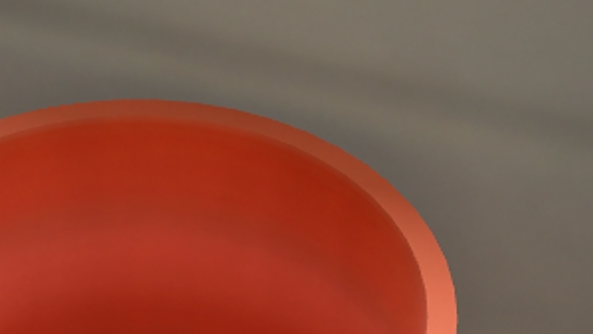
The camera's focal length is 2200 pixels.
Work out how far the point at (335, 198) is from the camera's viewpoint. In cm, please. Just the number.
39.3
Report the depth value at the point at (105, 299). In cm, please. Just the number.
42.6
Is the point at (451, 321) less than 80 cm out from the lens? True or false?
True
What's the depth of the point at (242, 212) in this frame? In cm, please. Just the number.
40.9
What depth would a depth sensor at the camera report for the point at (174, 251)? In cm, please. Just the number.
42.0
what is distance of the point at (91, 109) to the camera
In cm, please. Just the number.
40.2
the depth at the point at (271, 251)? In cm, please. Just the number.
41.2
